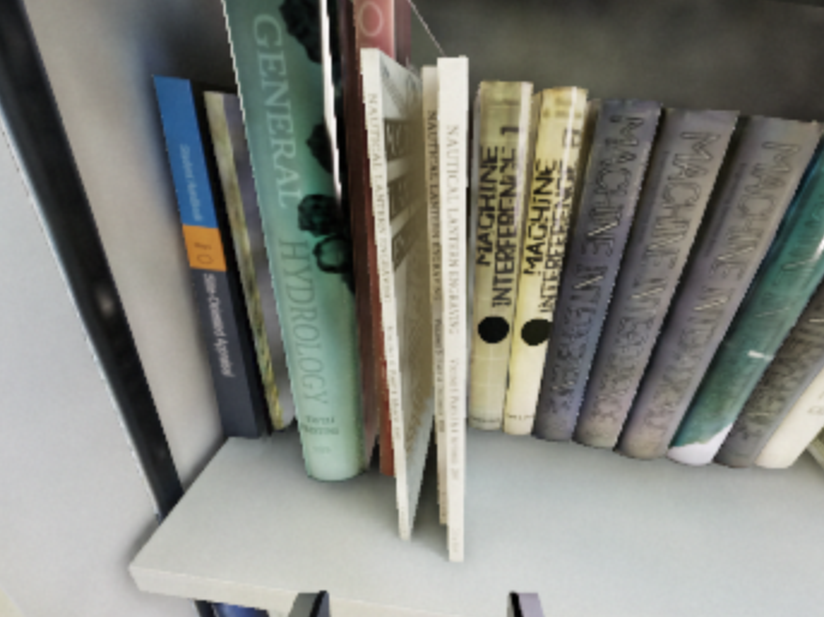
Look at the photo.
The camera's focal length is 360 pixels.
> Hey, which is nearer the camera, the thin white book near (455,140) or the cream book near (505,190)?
thin white book
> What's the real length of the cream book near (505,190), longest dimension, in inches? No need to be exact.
10
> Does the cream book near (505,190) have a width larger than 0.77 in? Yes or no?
Yes.
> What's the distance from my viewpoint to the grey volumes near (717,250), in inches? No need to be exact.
9
